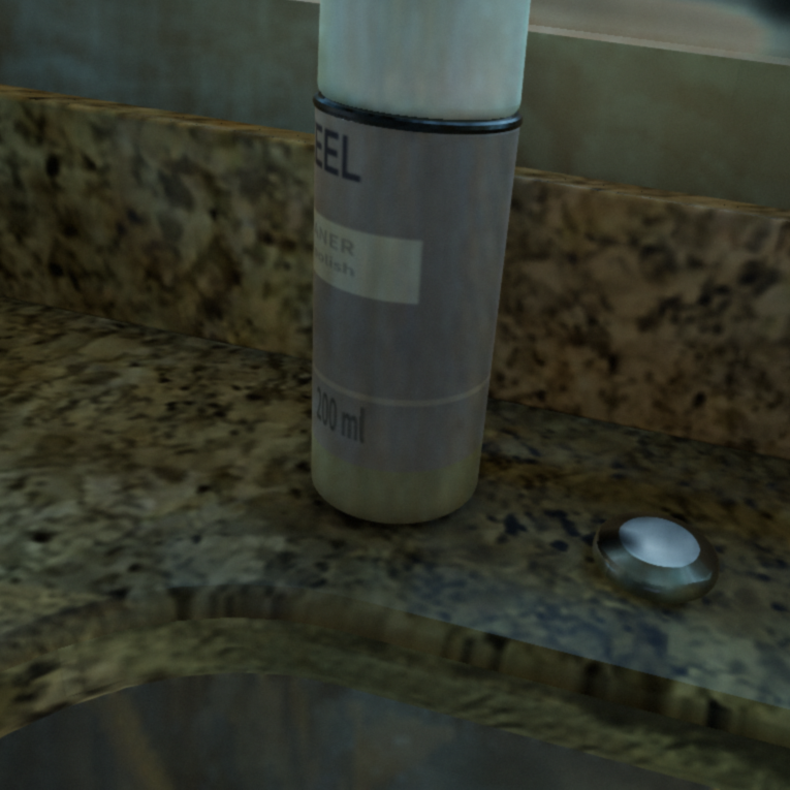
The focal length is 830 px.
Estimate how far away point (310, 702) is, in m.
0.291
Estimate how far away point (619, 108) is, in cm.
32.0
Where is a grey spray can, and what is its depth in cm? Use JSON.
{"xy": [449, 102], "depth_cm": 21.7}
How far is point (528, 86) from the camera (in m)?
0.324
